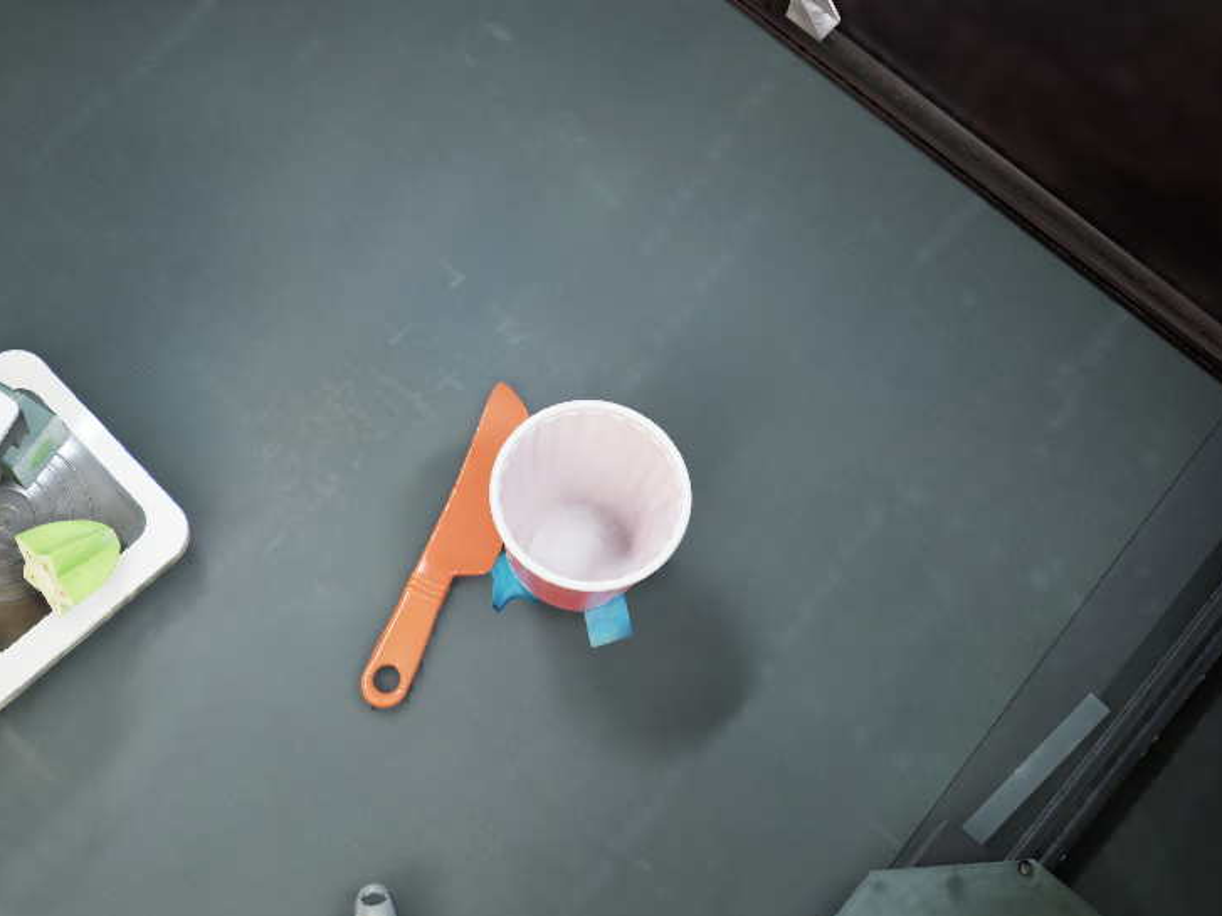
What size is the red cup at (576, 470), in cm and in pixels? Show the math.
True size: about 10.1 cm
Endpoints: (545, 408), (633, 584)
Size in the image = sqrt((633 - 545)^2 + (584 - 408)^2) = 197 px
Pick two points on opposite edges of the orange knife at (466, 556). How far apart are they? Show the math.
True size: about 3.8 cm
Endpoints: (428, 539), (490, 568)
Size in the image = sqrt((490 - 428)^2 + (568 - 539)^2) = 68 px
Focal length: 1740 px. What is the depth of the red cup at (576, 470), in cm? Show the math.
Depth = focal length * true size / size in the image = 1740 * 10.1 / 197 = 89.2 cm
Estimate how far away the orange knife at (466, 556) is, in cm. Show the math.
Depth = focal length * true size / size in the image = 1740 * 3.8 / 68 = 97.2 cm
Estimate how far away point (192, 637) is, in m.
0.948
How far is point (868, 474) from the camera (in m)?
1.003
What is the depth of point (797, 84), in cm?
108.1
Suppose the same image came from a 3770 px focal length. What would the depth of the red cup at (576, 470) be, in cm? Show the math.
Depth = focal length * true size / size in the image = 3770 * 10.1 / 197 = 193.3 cm
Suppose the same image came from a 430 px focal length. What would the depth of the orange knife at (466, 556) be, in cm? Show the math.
Depth = focal length * true size / size in the image = 430 * 3.8 / 68 = 24.0 cm
